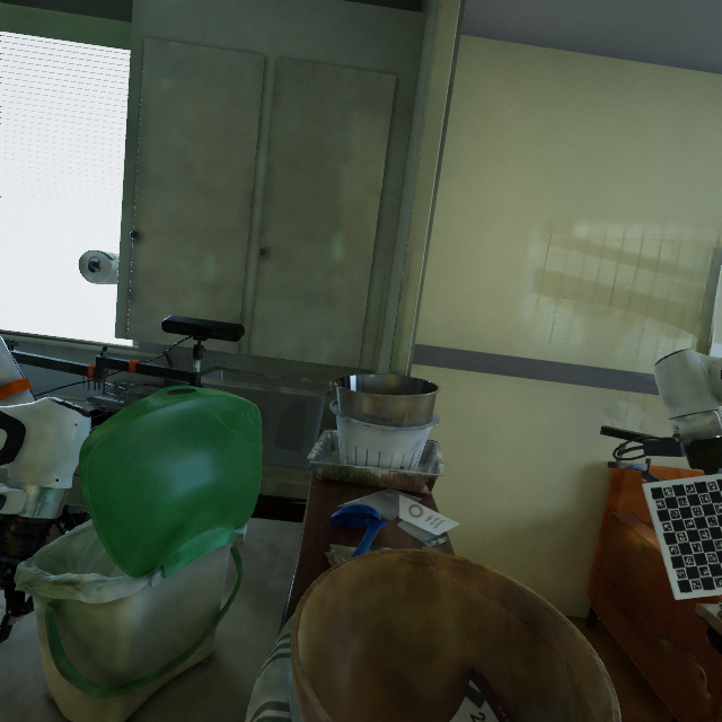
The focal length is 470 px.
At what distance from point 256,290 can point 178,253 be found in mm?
288

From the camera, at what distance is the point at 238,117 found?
153.4cm

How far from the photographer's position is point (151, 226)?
157.9 centimetres

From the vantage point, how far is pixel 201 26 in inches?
59.04

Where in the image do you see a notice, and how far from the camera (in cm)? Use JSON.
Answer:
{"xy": [423, 524], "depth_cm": 89.4}

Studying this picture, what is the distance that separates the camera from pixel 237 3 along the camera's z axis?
4.895 ft

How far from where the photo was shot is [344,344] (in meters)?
1.650

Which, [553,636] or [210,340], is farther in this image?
[210,340]

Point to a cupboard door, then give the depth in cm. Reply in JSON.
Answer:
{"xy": [316, 324], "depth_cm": 163.8}

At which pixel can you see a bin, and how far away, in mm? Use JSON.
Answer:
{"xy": [115, 656], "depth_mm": 569}

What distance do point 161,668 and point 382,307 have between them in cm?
123.4

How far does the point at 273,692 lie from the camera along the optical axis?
0.483m

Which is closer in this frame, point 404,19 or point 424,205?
point 424,205

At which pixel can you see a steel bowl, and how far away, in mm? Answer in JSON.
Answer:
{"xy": [377, 407], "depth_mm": 1004}

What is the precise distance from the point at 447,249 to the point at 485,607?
5.848 ft

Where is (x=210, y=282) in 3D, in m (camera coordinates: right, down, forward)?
(-0.516, -0.269, 1.610)

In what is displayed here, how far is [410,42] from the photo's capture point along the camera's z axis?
1517 mm

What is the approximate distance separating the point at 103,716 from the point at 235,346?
1.173m

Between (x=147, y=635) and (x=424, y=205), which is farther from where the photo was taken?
(x=424, y=205)

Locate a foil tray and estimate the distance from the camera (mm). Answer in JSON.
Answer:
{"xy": [433, 464], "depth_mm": 1127}

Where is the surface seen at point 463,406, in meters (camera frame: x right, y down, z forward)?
(0.484, 0.217, 2.227)

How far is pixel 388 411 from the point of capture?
1.004 m
